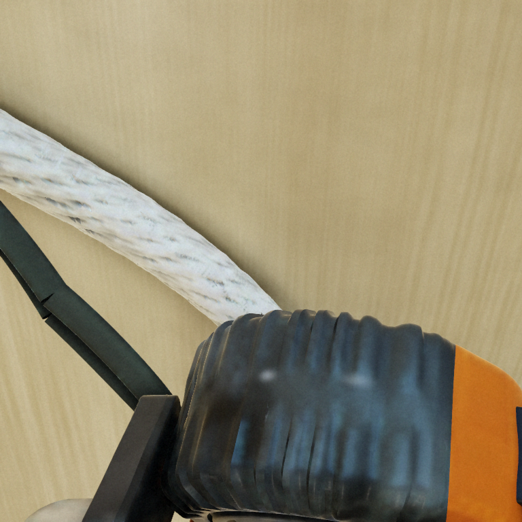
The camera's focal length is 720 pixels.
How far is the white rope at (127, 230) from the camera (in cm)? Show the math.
Real size: about 1.8 cm
Edge pixels: (114, 251), (149, 197)
Size in pixels = sqrt((149 - 114)^2 + (251 - 197)^2) = 64 px
Depth = focal length * real size / size in pixels = 720 * 1.8 / 64 = 20.2 cm
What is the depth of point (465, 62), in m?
0.197
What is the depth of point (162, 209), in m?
0.204
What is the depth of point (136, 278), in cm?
22.7
